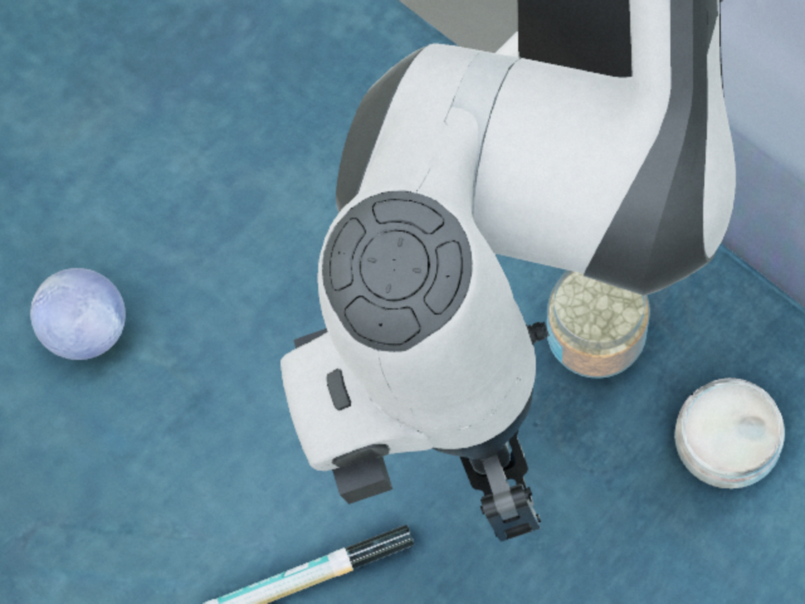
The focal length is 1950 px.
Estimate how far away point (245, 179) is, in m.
1.404
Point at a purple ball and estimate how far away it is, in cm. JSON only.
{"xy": [67, 327], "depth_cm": 130.2}
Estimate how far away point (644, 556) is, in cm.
128.9
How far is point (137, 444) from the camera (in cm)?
133.9
